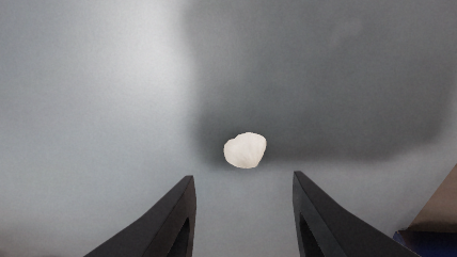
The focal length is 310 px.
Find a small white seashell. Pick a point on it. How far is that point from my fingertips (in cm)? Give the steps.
Where the fingertips would meet: at (244, 186), depth: about 11.6 cm
Small white seashell: at (254, 146), depth: about 13.2 cm
Forward = object depth - fingertip depth = 13.2 - 11.6 = 1.6 cm
Right of the fingertips: about 0.4 cm
Down from the fingertips: about -1.2 cm
Straight-line distance = sqrt(forward^2 + right^2 + down^2) = sqrt(1.6^2 + 0.4^2 + (-1.2)^2) = 2.0 cm
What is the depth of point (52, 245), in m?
0.161
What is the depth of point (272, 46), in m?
0.117
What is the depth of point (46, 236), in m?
0.158
